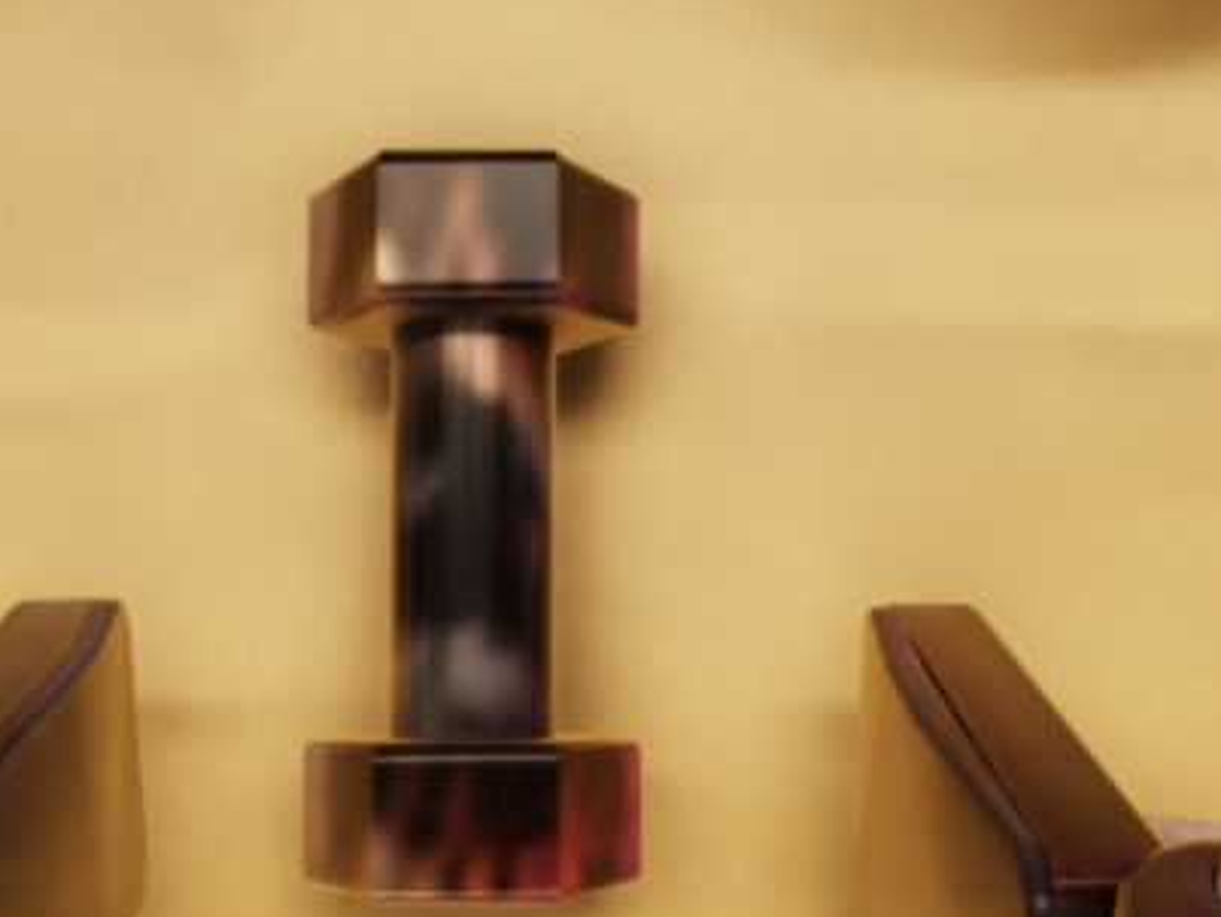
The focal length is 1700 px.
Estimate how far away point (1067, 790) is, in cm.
8.1
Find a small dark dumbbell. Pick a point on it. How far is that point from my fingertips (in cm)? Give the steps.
Where the fingertips would meet: at (498, 731), depth ≈ 11.4 cm
Small dark dumbbell: at (469, 742), depth ≈ 10.7 cm
Ahead = object depth − fingertip depth = 10.7 − 11.4 = -0.7 cm
Right of the fingertips ≈ -0.2 cm
Down from the fingertips ≈ 0.0 cm
Total distance = √(ahead² + right² + down²) = √((-0.7)² + (-0.2)² + 0.0²) = 0.7 cm
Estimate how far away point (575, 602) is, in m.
0.126
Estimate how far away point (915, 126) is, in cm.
12.9
